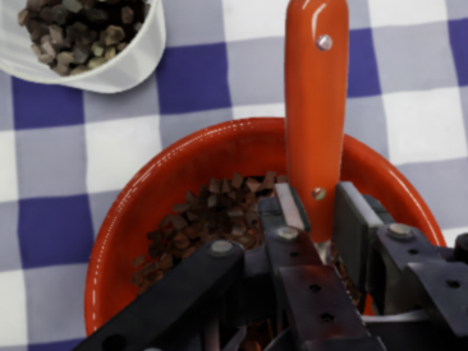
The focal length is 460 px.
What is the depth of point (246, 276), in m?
0.113
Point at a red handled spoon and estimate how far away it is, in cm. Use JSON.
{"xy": [326, 13], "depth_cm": 13.7}
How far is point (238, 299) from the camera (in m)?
0.113
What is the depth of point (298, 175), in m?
0.155
